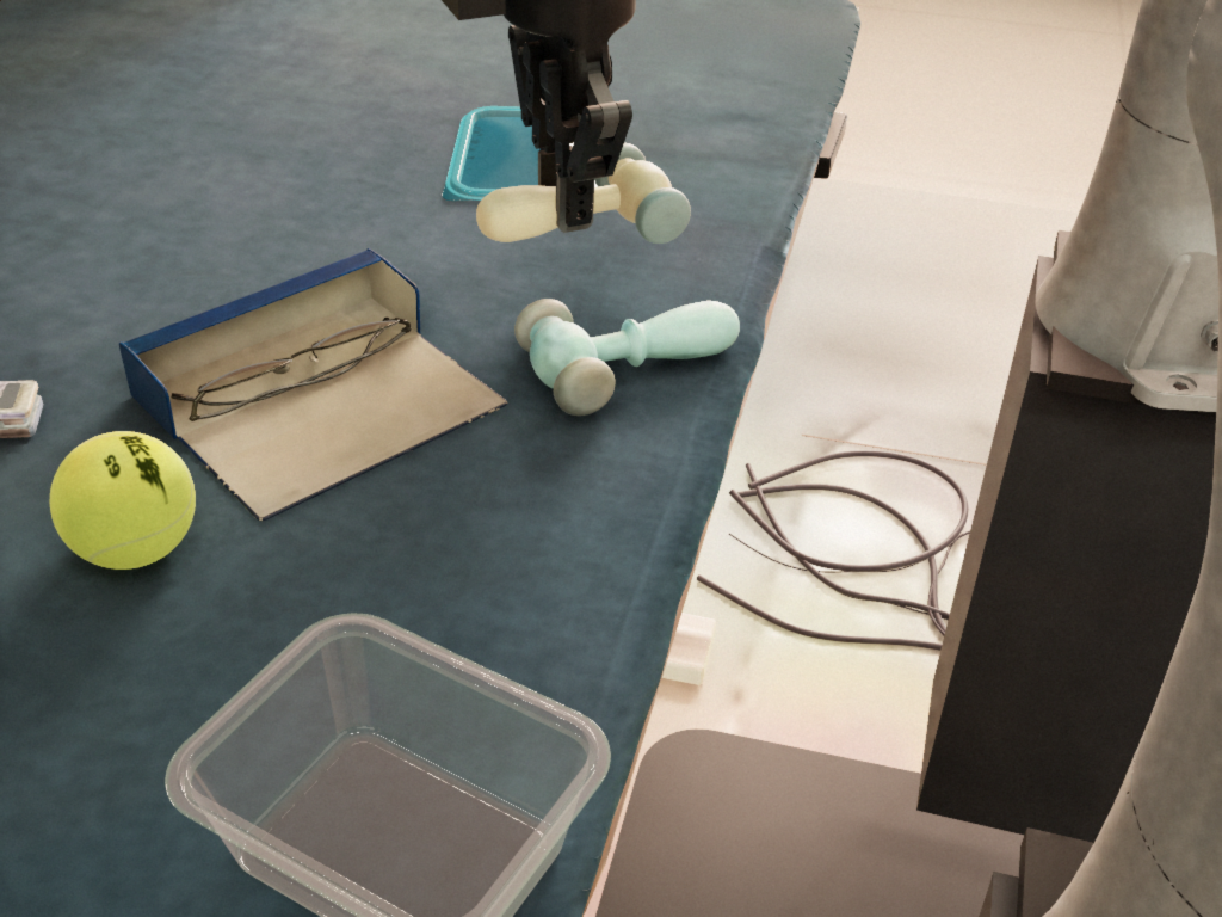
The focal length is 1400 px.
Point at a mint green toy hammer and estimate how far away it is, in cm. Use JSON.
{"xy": [656, 337], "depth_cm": 80.3}
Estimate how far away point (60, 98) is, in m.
1.083
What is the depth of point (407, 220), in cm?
94.8
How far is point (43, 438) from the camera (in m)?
0.756
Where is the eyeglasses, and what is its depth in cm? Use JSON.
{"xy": [228, 379], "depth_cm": 76.1}
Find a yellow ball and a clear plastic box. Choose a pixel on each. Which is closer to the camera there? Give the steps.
Yellow ball: pixel (139, 485), depth ≈ 64.4 cm
Clear plastic box: pixel (331, 812), depth ≈ 56.7 cm
Depths: 56.7 < 64.4
Answer: clear plastic box
